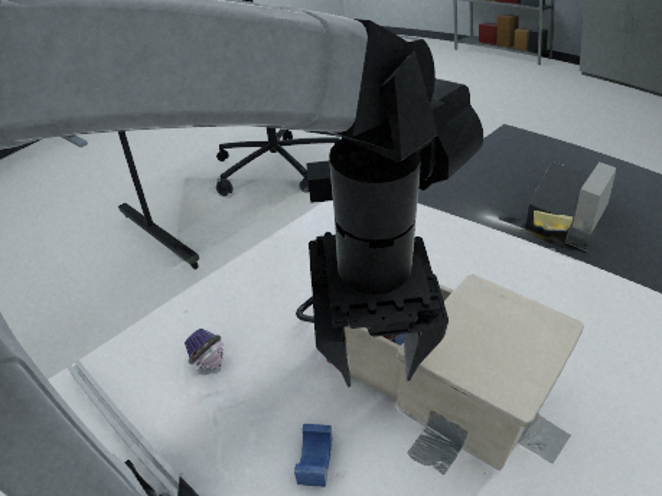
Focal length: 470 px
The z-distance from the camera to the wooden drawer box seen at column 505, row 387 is 39.8 cm.
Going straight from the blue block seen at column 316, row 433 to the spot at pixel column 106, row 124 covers 39.7 cm.
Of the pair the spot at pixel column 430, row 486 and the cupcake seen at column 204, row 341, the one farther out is the cupcake seen at column 204, row 341.
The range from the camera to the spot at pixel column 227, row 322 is 64.4 cm.
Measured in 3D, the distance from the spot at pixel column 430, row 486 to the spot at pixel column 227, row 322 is 35.6 cm.
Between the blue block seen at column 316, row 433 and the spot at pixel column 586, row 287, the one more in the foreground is the blue block seen at column 316, row 433.
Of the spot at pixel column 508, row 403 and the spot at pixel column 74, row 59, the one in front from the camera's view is the spot at pixel column 74, row 59.
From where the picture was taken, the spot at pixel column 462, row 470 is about 43.9 cm away.
